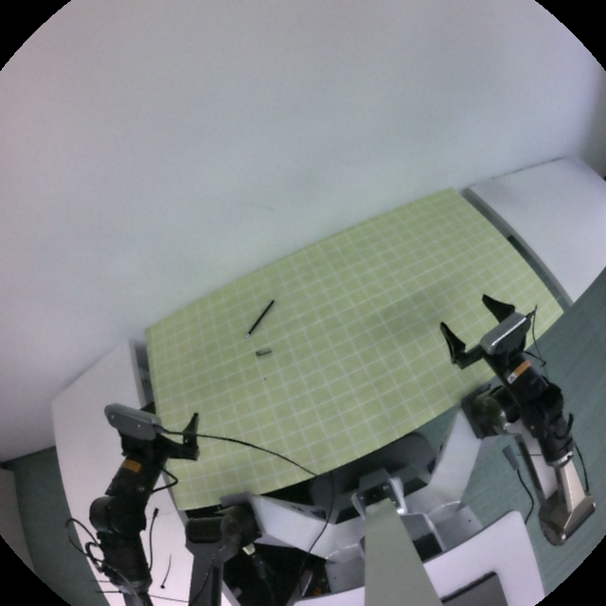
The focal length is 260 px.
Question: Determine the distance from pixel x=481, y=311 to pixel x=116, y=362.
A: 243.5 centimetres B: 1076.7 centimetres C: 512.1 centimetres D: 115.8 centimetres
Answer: D

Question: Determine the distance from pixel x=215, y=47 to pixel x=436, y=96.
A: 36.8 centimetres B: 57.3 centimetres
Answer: B

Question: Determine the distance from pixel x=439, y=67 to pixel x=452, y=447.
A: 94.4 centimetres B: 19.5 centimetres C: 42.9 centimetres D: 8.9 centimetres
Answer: A

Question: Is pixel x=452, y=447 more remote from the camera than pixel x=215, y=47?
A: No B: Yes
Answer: B

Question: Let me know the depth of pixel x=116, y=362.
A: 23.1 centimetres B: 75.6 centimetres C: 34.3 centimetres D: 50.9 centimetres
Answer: B

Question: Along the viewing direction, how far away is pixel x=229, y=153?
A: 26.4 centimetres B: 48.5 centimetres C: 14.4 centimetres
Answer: B

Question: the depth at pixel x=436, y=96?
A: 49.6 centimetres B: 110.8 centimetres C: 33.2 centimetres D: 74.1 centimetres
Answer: A

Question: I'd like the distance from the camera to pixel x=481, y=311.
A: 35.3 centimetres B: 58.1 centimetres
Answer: B

